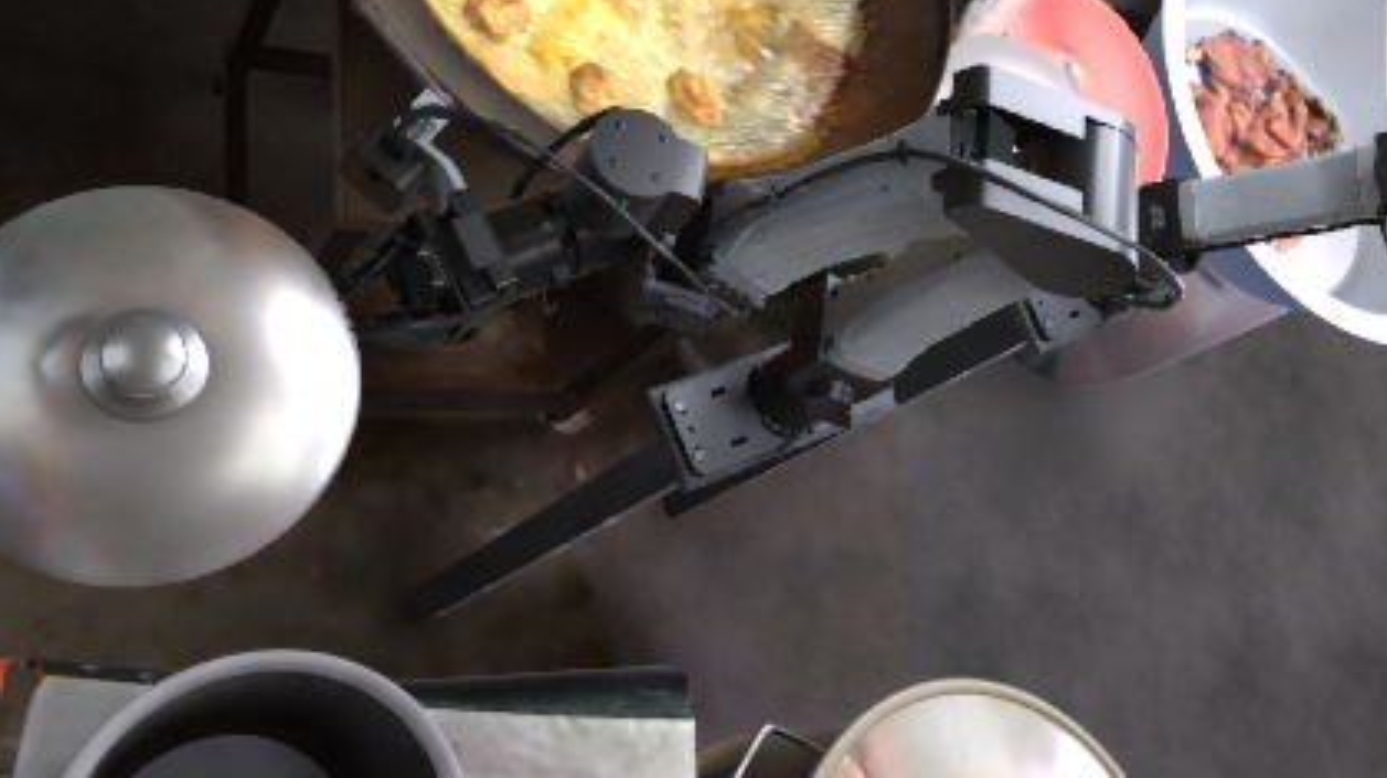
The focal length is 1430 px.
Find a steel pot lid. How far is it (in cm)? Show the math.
Position in the image: (187, 336)
Endpoints: (177, 188), (177, 582)
Size in the image = 582 − 188 = 394 px
True size ≈ 20.9 cm
Depth = focal length × true size ÷ size in the image = 1430 × 20.9 ÷ 394 = 75.9 cm
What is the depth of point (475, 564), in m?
1.62
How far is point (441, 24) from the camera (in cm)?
118.4
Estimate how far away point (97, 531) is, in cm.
69.9
